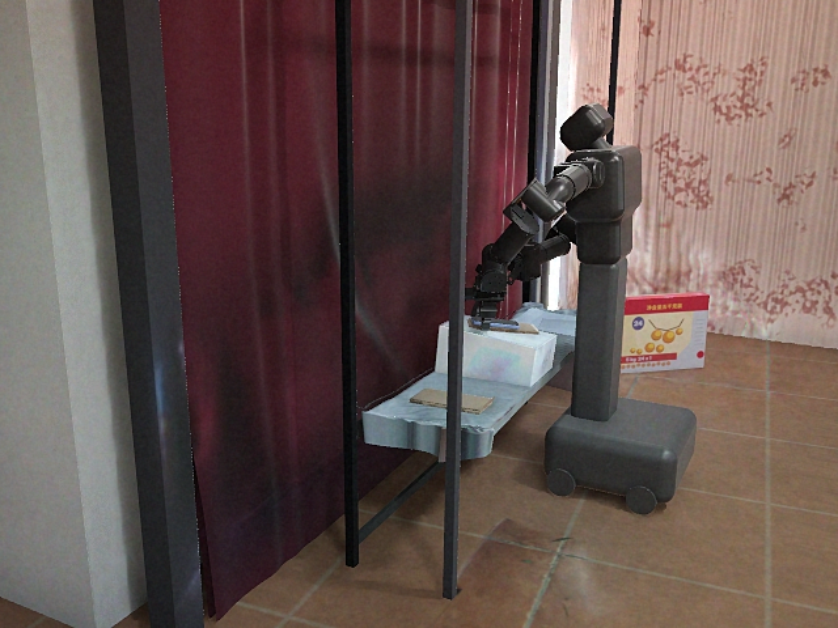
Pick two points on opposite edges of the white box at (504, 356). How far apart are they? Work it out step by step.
Actual span ≈ 17.2 cm
Edges: (501, 381), (509, 332)
Span in the image = √((509 − 501)² + (381 − 332)²) = 50 px
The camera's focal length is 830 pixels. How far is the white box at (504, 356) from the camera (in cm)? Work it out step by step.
Distance = focal length × actual span / span in the image = 830 × 17.2 / 50 = 285.5 cm
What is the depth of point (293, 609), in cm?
228.0
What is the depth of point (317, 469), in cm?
257.7
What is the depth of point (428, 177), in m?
3.049
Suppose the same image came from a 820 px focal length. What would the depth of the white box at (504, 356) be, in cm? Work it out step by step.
Distance = focal length × actual span / span in the image = 820 × 17.2 / 50 = 282.1 cm
